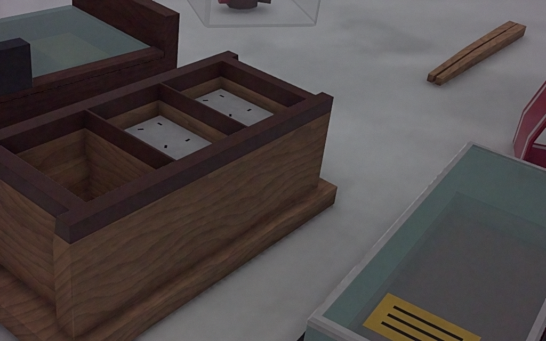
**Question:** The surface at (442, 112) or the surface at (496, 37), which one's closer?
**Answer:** the surface at (442, 112)

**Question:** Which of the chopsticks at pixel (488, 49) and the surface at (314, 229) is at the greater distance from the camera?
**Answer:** the chopsticks at pixel (488, 49)

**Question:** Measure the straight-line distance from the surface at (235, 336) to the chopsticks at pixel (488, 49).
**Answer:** 345 mm

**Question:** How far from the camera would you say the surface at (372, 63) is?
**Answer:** 497 mm

